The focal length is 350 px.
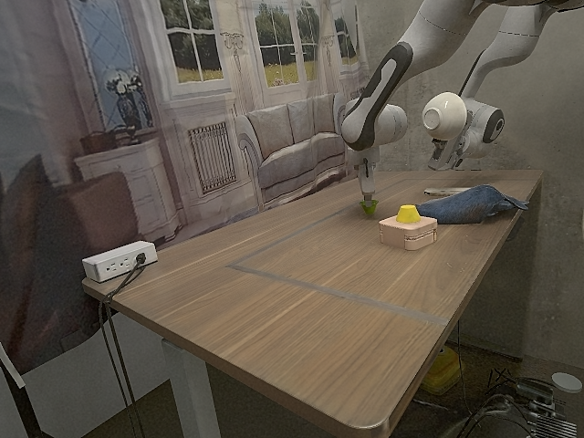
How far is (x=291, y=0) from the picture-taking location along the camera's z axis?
3.986 feet

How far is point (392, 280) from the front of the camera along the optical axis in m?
0.613

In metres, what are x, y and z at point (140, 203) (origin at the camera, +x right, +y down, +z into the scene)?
(-0.387, -0.041, 0.889)

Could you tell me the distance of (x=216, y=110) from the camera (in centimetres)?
103.4

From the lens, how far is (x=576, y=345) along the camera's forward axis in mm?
1495

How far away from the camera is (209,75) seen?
100.4cm

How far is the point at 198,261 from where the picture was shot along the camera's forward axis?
0.824 metres

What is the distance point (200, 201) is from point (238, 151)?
0.213 meters

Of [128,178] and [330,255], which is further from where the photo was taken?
[128,178]

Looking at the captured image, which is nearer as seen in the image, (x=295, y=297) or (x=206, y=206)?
(x=295, y=297)

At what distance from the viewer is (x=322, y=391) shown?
0.379 m

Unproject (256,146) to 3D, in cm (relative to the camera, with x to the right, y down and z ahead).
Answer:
(-12.0, -24.8, 118.5)

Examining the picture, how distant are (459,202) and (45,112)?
94.4 cm

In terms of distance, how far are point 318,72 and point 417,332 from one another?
1.243 meters

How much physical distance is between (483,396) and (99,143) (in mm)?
1641

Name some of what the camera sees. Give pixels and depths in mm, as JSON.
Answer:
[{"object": "yellow cup", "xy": [403, 213], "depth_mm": 759}, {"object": "white power strip", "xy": [102, 268], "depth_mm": 757}, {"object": "blue towel", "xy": [465, 207], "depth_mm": 839}, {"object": "white bowl", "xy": [451, 122], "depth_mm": 993}, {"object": "pink box", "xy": [401, 233], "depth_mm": 738}]

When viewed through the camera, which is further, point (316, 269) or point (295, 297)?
point (316, 269)

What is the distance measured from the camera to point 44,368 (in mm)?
1344
